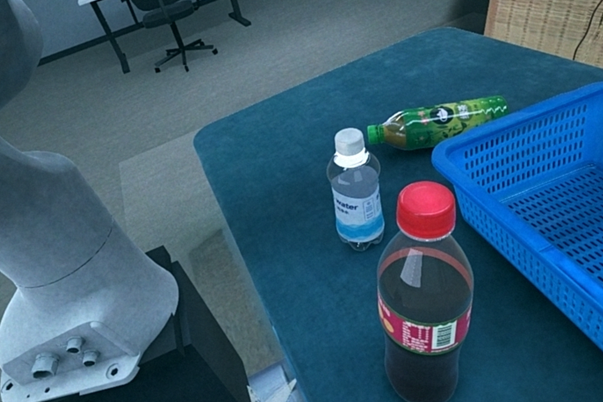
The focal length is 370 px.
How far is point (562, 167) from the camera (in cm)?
48.6
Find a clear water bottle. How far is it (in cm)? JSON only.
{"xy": [362, 224], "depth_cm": 44.2}
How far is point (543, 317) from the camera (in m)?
0.37
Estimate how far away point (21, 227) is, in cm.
30.4
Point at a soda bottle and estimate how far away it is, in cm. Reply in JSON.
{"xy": [436, 323], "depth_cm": 23.4}
